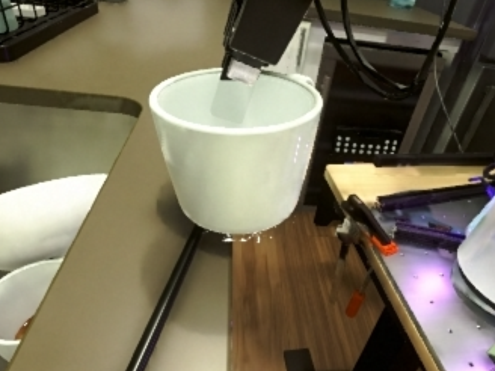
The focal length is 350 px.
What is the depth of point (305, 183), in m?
1.61
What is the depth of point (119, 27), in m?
0.61
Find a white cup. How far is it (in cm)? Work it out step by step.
Pixel: (234, 186)
Opposite edges: (163, 155), (310, 155)
Span in pixels = 310 − 163 = 147 px
True span ≈ 7.5 cm
Depth = focal length × true span ÷ span in pixels = 350 × 7.5 ÷ 147 = 17.9 cm
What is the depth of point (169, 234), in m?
0.22
